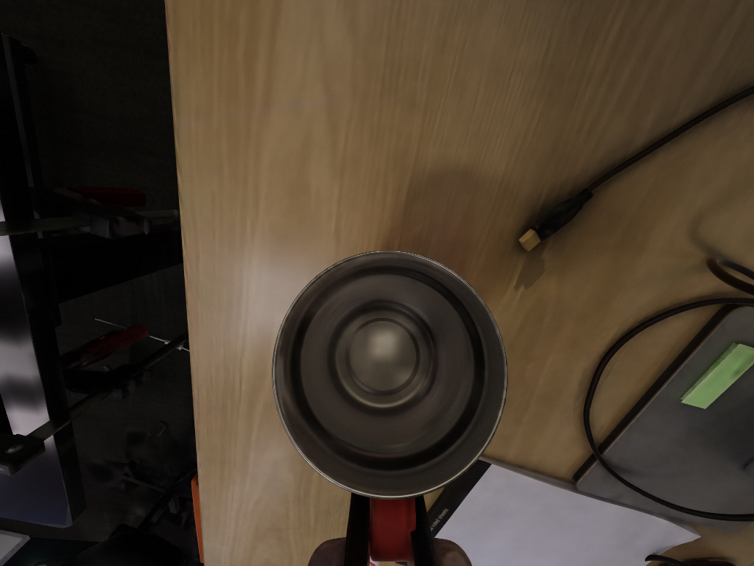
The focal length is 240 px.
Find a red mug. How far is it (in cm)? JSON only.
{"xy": [382, 320], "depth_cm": 17.4}
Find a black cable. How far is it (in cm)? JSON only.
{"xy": [573, 207], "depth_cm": 16.6}
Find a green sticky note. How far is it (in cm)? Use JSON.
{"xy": [705, 391], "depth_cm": 21.8}
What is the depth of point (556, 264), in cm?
19.4
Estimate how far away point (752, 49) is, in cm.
14.8
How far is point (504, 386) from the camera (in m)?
0.084
